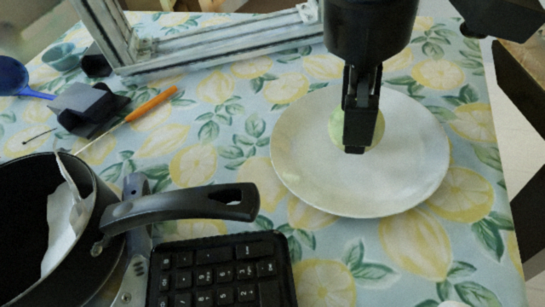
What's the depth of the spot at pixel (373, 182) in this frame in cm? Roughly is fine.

It's roughly 37 centimetres from the lens.

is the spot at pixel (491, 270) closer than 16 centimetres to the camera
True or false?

False

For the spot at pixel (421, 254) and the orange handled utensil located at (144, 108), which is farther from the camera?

The orange handled utensil located at (144, 108) is deeper.

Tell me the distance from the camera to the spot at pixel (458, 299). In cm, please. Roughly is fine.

29 centimetres from the camera.

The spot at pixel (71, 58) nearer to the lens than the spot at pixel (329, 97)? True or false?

False

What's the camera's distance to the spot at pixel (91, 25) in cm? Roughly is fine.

Depth: 48 centimetres.

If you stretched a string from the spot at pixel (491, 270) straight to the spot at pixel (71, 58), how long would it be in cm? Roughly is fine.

~77 centimetres

